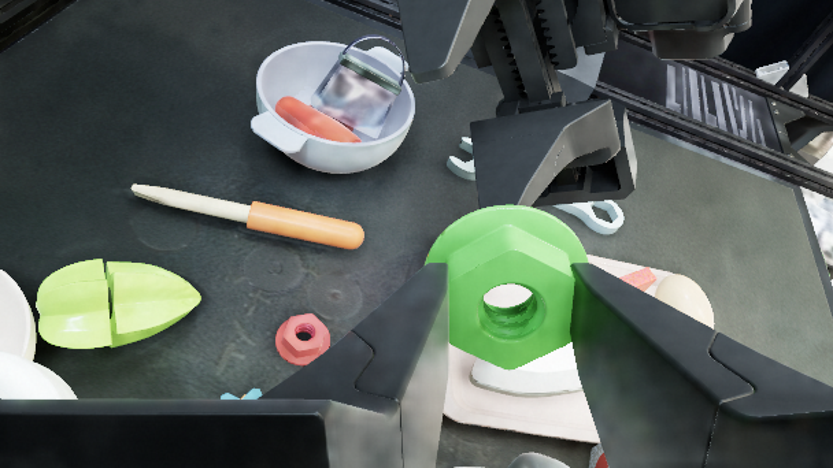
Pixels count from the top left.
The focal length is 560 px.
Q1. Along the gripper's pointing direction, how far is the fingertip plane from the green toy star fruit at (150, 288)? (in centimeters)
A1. The green toy star fruit at (150, 288) is 17.1 cm ahead.

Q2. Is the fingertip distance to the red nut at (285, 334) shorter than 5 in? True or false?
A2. False

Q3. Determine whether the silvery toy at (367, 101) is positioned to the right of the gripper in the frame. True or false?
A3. False

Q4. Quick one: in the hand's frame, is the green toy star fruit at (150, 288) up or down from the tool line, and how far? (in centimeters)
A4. For the arm to point straight at the green toy star fruit at (150, 288), its up/down shift in the tool frame is 10.0 cm down.

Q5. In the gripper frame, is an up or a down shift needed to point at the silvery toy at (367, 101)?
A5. In the gripper's own frame, pointing straight at the silvery toy at (367, 101) requires the gripper to move down.

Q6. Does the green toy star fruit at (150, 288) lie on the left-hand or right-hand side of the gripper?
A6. It's left for the green toy star fruit at (150, 288).

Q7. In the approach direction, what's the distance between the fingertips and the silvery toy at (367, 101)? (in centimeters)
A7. 35.0 cm.

